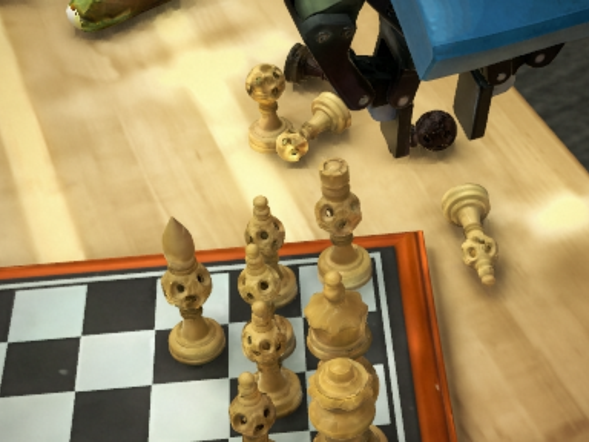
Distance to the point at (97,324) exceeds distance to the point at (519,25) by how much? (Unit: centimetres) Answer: about 30.6cm
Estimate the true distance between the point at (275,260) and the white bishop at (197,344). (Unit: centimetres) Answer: about 6.2cm
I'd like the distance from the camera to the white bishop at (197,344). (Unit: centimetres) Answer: about 67.0cm
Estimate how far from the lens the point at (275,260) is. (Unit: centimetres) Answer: about 69.0cm
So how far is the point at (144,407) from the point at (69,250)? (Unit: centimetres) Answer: about 15.9cm
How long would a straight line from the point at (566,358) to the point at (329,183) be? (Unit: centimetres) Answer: about 15.8cm
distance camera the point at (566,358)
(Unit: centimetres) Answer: about 68.4cm
